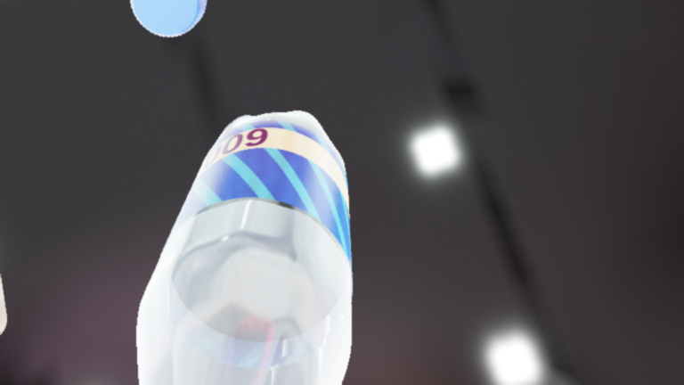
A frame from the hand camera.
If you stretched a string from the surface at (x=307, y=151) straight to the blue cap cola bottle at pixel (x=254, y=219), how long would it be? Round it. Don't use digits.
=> seven centimetres
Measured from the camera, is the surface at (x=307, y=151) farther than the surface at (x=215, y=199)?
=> yes
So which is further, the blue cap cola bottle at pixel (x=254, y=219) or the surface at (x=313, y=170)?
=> the surface at (x=313, y=170)
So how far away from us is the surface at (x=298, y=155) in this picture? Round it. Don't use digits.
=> twenty-seven centimetres
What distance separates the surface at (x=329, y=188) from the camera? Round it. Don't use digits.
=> twenty-seven centimetres
